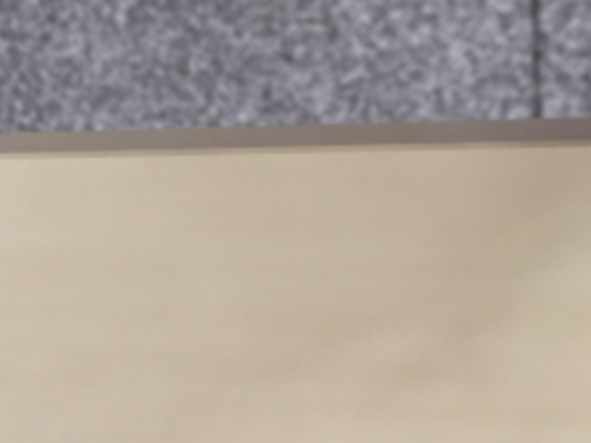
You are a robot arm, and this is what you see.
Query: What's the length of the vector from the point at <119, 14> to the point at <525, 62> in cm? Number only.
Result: 33.3
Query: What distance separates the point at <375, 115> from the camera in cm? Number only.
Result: 102.7
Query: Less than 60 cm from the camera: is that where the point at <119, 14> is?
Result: nope
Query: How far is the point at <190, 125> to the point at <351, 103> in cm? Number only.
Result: 14.0
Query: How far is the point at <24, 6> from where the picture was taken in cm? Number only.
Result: 106.4
